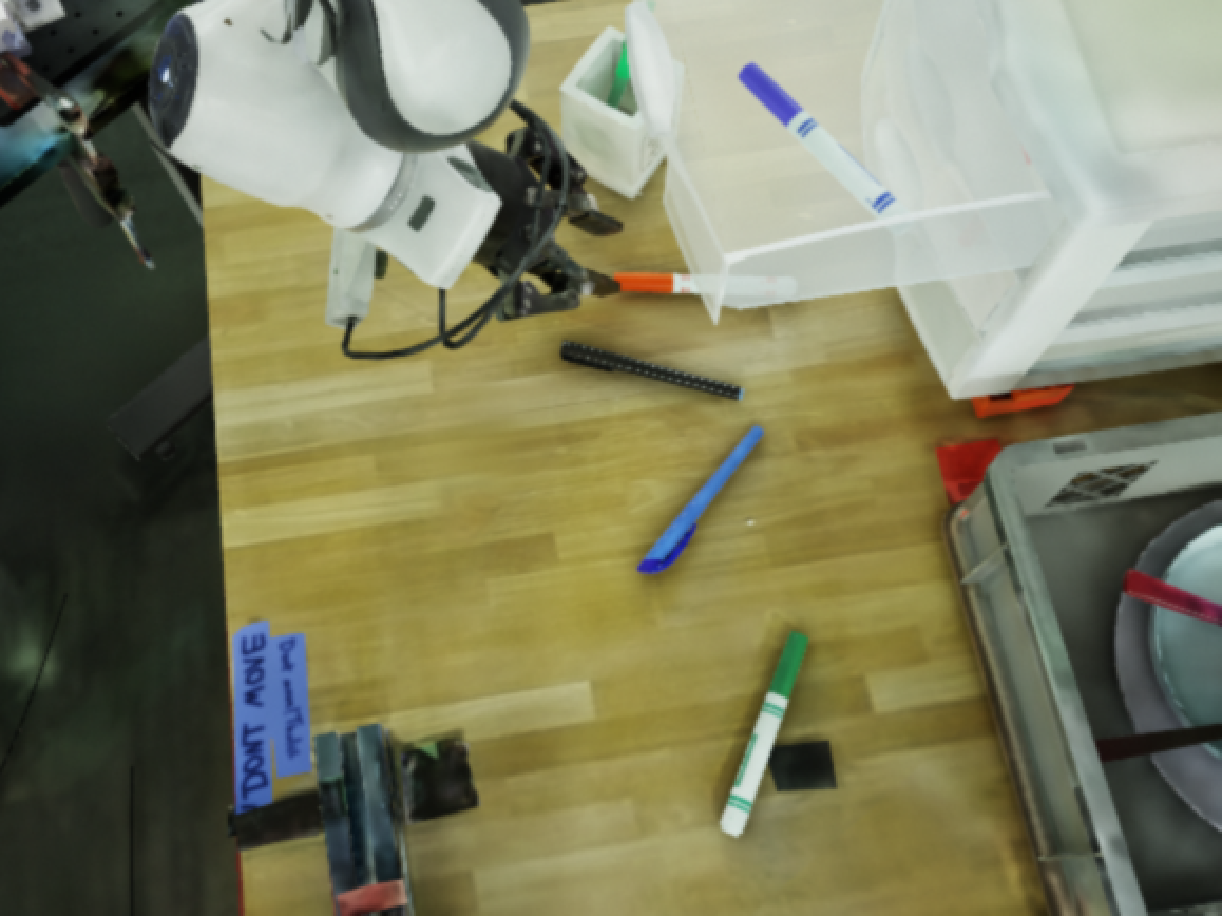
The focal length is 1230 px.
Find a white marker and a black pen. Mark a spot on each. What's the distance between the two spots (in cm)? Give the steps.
White marker: at (760, 739), depth ≈ 80.4 cm
Black pen: at (684, 380), depth ≈ 90.0 cm
Gap in the image plane ≈ 24.0 cm
Depth gap = 90.0 - 80.4 = 9.6 cm
Straight-line distance = √(gap in the image plane² + depth gap²) = √(24.0² + 9.6²) = 25.8 cm
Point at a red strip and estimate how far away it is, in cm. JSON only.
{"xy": [1172, 594], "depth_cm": 79.8}
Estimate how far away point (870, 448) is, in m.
0.888
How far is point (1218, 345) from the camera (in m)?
0.819
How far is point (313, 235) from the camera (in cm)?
96.9
